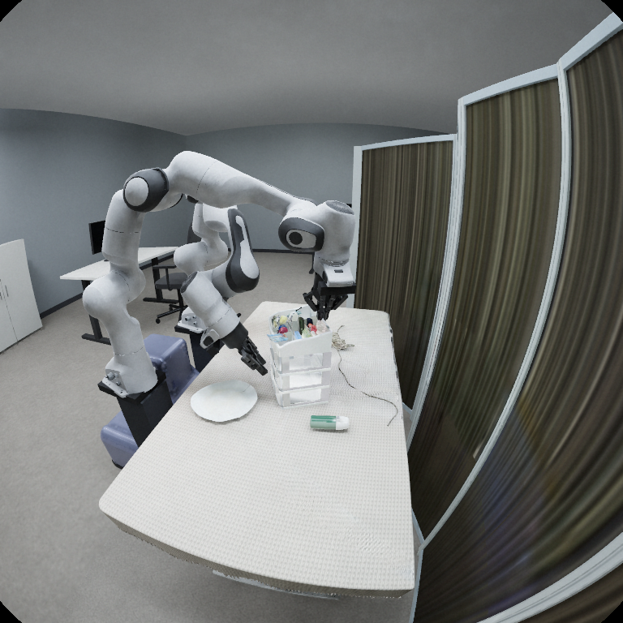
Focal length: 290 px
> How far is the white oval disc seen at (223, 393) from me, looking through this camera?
88.5 centimetres.
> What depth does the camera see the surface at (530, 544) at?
29.3 centimetres.
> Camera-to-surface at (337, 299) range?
82.6 centimetres.
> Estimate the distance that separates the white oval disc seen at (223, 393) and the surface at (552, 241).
98.9 centimetres.
